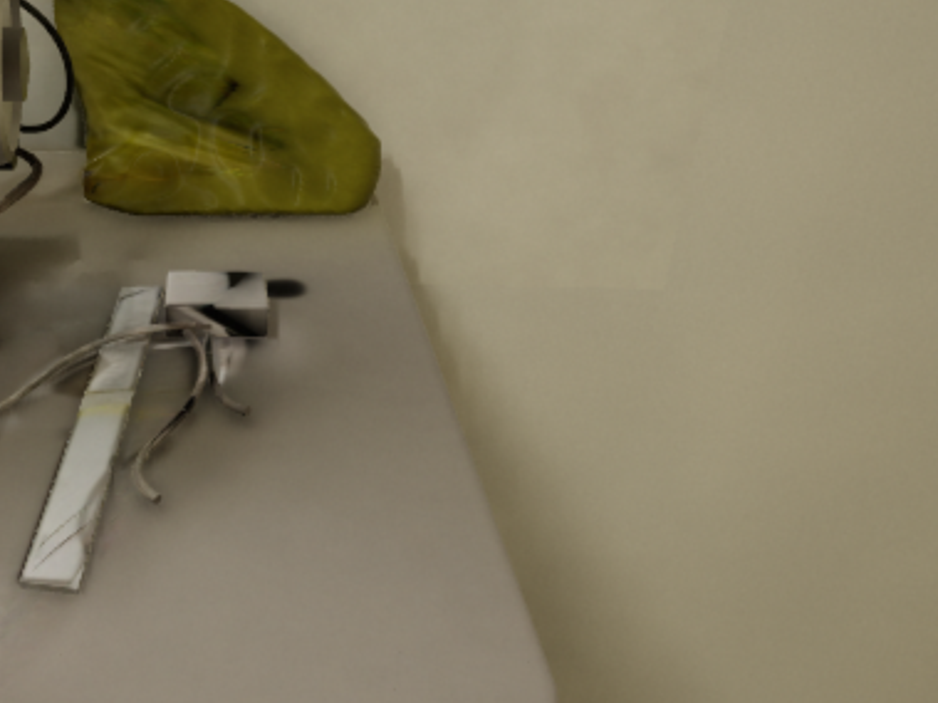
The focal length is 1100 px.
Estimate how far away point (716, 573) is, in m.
1.231
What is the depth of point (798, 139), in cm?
100.6
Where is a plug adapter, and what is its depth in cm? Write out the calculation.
Pixel: (214, 303)
Endpoints: (165, 304), (269, 304)
Size in pixels = 269 - 165 = 104 px
Real size ≈ 6.1 cm
Depth = focal length * real size / size in pixels = 1100 * 6.1 / 104 = 64.5 cm
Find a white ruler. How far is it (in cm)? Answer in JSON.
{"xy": [75, 488], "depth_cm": 52.2}
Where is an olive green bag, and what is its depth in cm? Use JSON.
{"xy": [176, 139], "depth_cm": 84.7}
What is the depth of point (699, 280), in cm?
105.9
